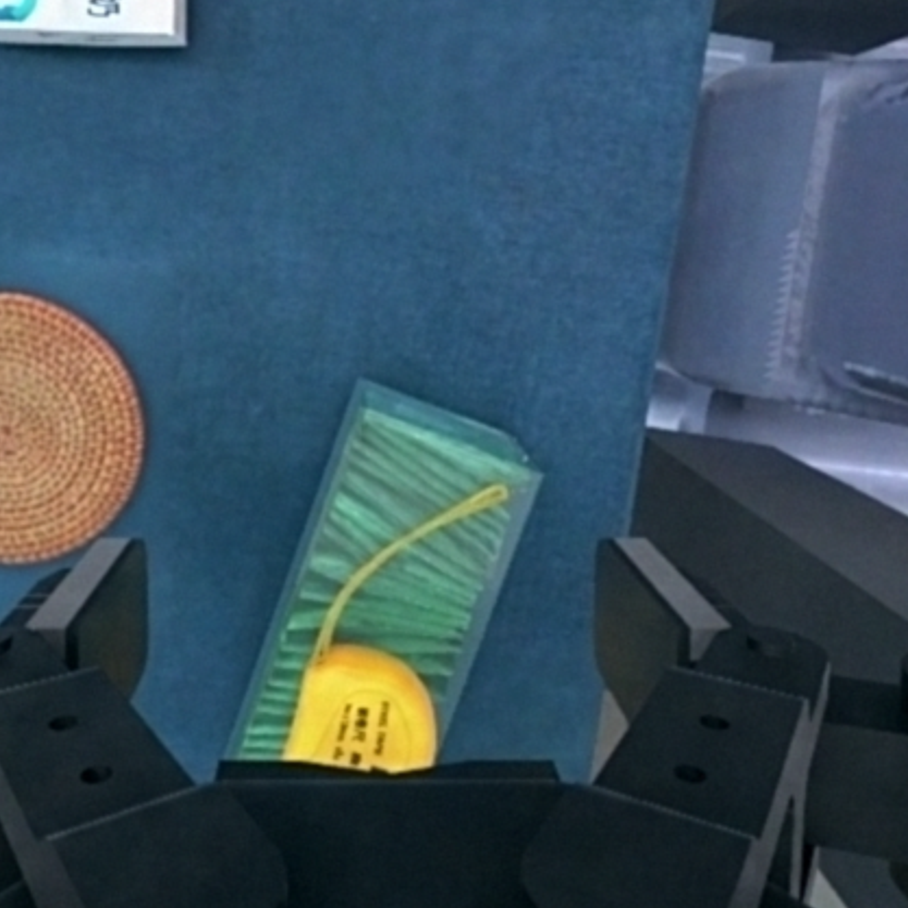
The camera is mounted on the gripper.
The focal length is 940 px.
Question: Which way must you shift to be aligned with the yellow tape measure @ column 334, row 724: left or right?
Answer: I'm going with left.

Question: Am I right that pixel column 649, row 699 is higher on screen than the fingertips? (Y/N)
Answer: N.

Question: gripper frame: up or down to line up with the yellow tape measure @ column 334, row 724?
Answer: Go down.

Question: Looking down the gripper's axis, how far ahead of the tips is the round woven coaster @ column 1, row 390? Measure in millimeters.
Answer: I'd say 378 millimeters.

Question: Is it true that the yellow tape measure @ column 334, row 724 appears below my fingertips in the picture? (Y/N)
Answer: Y.

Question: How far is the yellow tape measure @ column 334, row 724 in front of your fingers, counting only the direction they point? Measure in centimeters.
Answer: 25.1 centimeters from the fingertips.

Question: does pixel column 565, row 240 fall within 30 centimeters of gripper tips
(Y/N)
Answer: N

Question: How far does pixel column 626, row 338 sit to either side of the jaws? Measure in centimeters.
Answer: Something like 15.3 centimeters right.

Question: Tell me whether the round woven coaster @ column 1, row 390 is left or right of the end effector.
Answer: Left, I think.

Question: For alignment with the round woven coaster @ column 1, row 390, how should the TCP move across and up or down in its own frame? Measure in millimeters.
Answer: Go 202 millimeters left and 32 millimeters down.

